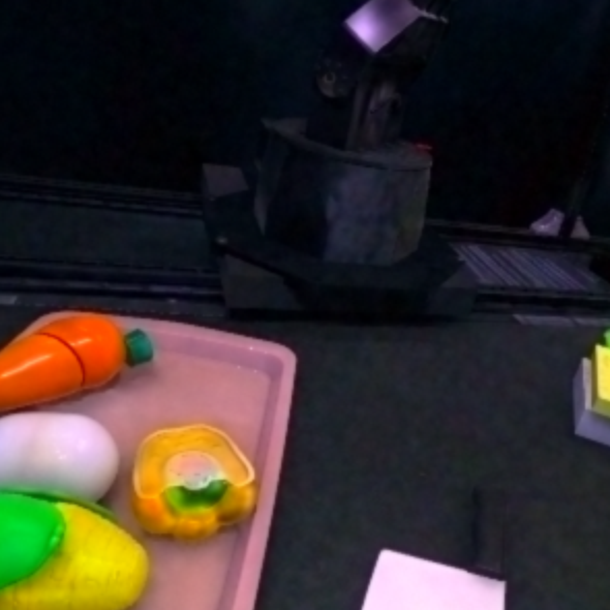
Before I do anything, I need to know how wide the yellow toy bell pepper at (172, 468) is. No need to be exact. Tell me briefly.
5 cm wide.
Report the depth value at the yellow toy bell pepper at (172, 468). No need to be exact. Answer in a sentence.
I'd say 24 cm.
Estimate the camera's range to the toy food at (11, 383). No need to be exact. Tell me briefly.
About 26 cm.
